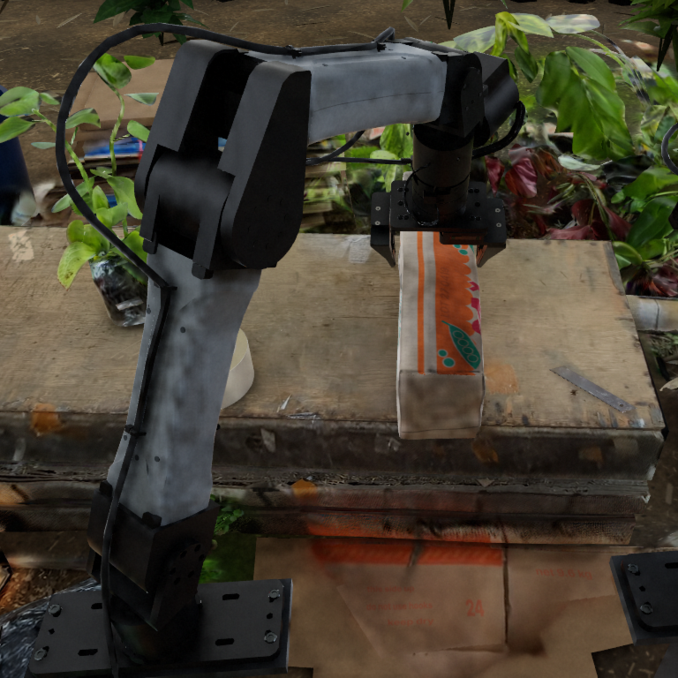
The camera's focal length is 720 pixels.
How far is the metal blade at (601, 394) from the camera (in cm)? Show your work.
True size ≈ 9.9 cm
Edges: (556, 368), (629, 410)
Size in pixels = √((629 - 556)² + (410 - 368)²) = 84 px
Depth = focal length · true size / size in pixels = 720 · 9.9 / 84 = 84.9 cm
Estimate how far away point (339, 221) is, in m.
1.50
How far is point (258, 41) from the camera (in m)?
2.29
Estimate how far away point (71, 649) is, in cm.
59.1
